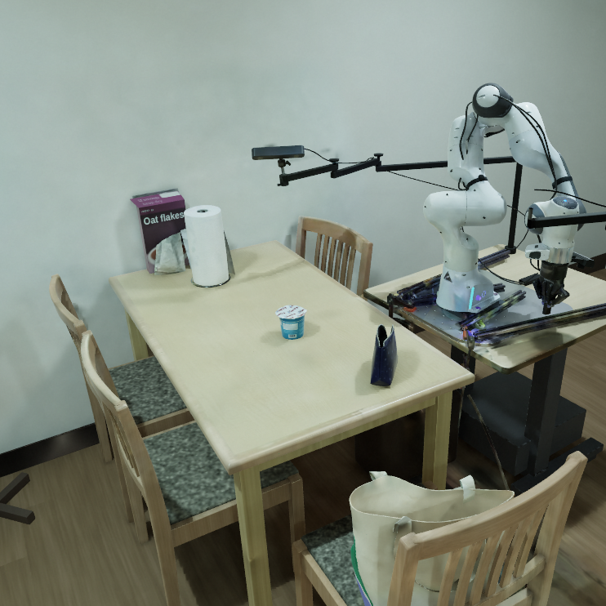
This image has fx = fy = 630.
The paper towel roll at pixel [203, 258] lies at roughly 2.36 metres from the camera.
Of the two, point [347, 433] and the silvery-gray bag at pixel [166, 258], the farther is the silvery-gray bag at pixel [166, 258].
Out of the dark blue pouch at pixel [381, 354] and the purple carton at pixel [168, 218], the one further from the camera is the purple carton.
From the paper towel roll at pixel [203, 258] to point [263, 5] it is 1.02 metres.
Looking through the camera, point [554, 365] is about 2.18 metres away.
